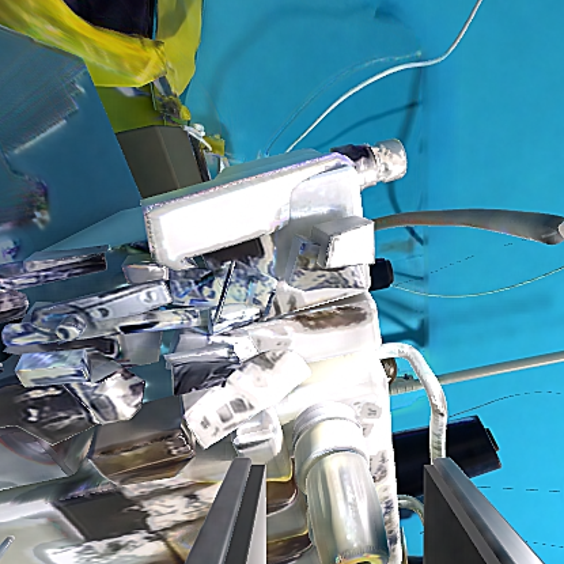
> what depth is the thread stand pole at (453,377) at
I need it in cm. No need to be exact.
47
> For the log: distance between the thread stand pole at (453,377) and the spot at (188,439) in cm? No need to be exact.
50
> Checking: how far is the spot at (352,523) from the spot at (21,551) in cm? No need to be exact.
10
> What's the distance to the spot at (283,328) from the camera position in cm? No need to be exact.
9
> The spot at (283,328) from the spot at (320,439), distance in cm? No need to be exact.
3
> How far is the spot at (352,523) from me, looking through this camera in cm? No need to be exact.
6
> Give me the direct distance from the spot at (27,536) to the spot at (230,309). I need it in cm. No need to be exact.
9
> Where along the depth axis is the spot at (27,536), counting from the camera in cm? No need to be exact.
10
